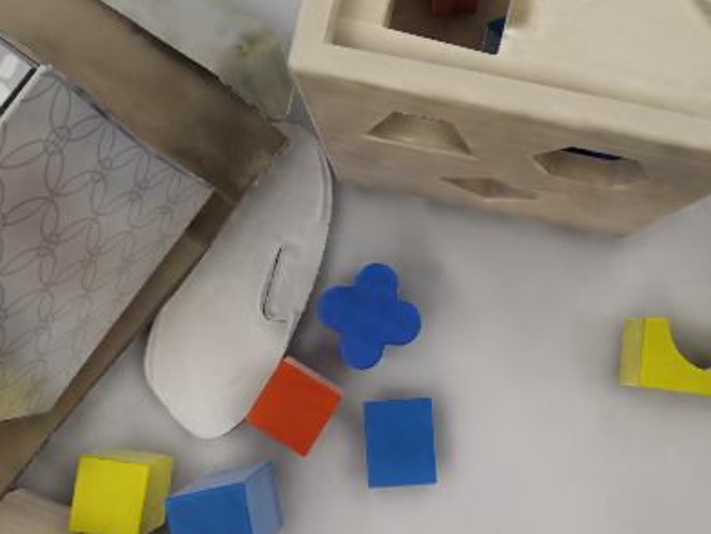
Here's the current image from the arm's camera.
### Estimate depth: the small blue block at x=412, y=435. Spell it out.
three hundred fifteen millimetres

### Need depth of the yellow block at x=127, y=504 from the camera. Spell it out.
three hundred seven millimetres

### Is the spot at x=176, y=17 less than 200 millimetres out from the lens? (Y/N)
N

